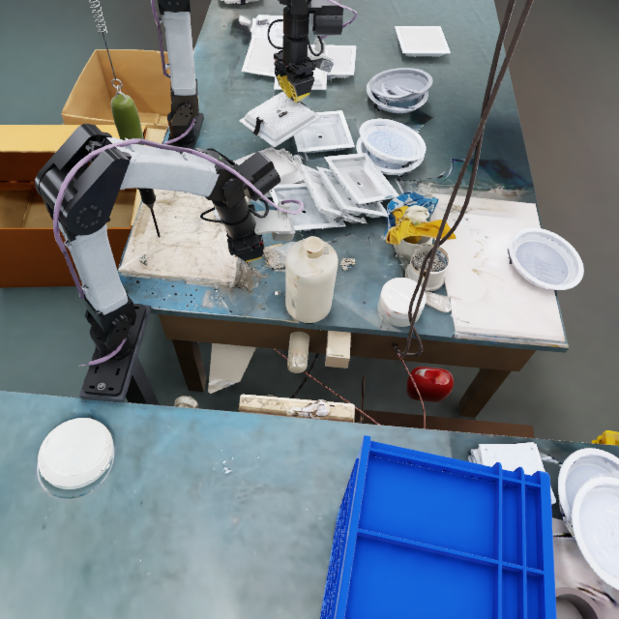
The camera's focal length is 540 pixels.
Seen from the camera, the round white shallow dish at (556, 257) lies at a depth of 1.2 m.
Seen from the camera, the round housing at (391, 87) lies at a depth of 1.5 m.
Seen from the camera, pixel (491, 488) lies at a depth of 0.6 m.
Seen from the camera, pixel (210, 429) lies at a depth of 1.0 m.
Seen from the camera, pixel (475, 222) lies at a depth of 1.3 m.
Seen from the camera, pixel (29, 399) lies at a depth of 1.0 m.
